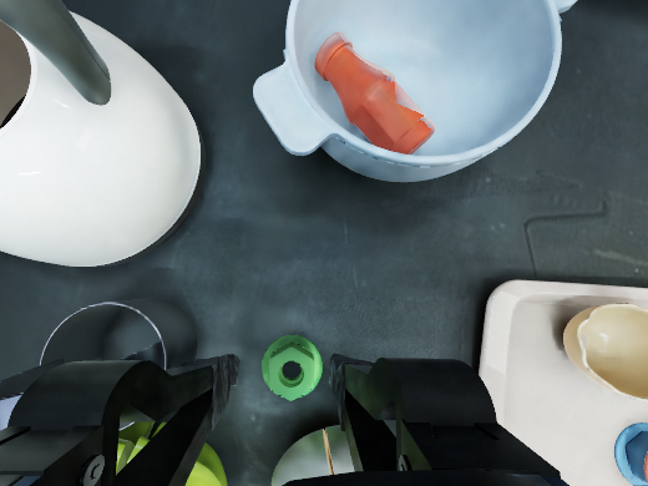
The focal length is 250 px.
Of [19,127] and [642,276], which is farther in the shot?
[642,276]

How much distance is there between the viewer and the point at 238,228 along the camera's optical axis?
149 mm

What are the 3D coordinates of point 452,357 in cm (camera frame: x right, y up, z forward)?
(7.3, -6.7, 14.9)

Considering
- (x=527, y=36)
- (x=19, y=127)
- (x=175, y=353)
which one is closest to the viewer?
(x=19, y=127)

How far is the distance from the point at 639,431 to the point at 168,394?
236 mm

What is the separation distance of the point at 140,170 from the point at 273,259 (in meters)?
0.078

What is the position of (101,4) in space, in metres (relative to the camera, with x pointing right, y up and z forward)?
(-0.152, 0.161, 0.165)

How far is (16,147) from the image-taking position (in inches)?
3.12

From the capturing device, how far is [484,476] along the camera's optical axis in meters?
0.024

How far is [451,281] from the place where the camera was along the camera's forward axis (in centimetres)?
15.6

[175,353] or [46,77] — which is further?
[175,353]

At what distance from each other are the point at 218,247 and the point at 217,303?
0.033 m

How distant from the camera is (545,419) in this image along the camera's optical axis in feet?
0.475

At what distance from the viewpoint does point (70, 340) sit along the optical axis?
0.365 ft

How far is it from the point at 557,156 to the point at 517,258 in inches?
2.87

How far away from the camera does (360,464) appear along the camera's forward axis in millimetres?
76

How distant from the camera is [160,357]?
101 mm
